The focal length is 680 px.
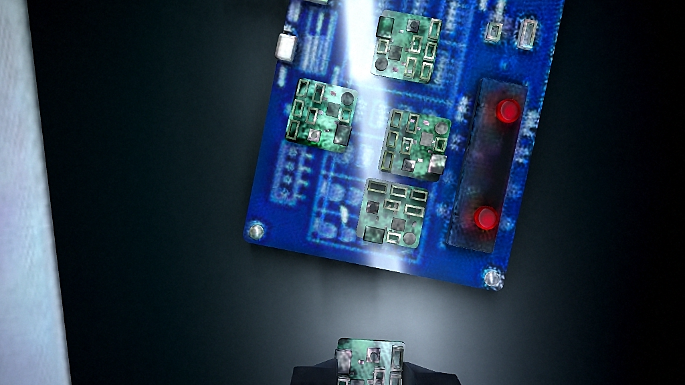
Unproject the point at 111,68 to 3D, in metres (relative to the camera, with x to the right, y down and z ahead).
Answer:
(-0.093, -0.050, 0.275)

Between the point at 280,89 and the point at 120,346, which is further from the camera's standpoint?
the point at 120,346

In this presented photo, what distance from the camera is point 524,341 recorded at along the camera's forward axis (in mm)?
280

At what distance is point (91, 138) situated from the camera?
10.89 inches

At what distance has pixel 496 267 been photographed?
10.27 inches

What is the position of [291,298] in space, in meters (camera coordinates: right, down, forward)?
(-0.021, 0.043, 0.279)

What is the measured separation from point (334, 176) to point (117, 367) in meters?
0.121

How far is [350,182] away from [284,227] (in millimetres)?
30

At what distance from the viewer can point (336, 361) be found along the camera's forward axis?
0.214 m

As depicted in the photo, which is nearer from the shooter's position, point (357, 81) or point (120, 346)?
point (357, 81)

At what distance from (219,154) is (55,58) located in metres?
0.076

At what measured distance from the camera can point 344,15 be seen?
25.6cm

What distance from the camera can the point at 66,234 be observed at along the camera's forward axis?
10.96 inches

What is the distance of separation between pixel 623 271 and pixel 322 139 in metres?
0.135

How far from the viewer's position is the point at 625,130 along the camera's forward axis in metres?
0.276

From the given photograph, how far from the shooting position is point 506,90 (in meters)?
0.251
